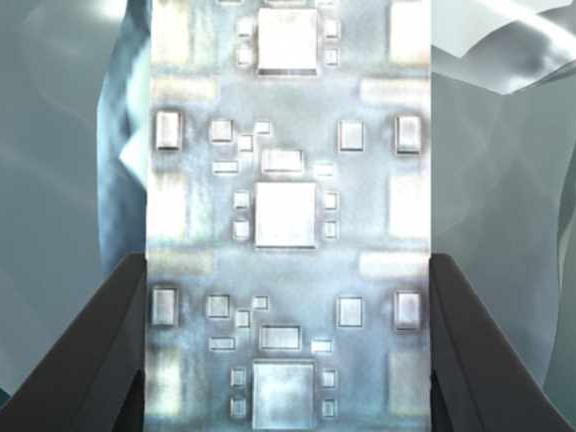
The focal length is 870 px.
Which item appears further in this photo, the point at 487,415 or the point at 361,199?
the point at 361,199

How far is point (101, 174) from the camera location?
0.122m

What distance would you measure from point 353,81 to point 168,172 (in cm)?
2.6

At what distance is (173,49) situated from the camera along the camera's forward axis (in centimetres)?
11.3

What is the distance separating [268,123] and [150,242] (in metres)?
0.021

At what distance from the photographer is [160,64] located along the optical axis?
113 mm

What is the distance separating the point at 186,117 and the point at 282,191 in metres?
0.016

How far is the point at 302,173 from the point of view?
0.111 meters

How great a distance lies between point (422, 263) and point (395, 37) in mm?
29

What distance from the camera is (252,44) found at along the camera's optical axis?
0.113 metres

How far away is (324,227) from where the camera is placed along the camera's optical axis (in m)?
0.110

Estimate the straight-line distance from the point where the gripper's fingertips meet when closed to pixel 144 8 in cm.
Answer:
4.4

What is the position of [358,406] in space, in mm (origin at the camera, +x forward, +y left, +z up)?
(109, -9, -24)

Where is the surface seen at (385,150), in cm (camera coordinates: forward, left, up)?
(11.1, -1.2, 0.8)

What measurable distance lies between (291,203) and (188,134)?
0.64 inches

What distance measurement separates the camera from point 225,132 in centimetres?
11.1

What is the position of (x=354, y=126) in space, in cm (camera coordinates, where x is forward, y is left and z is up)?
(11.1, -0.8, 1.1)

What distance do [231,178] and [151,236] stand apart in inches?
0.49

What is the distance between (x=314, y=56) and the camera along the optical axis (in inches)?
4.32

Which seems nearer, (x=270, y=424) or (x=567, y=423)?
(x=567, y=423)

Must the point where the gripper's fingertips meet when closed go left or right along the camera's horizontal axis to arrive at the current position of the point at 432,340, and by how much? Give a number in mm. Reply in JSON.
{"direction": "right", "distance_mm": 17}

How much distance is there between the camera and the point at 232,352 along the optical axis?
110 mm

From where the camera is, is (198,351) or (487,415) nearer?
(487,415)

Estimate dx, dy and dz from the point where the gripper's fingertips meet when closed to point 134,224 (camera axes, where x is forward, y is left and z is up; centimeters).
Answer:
(0.4, 2.2, 0.8)
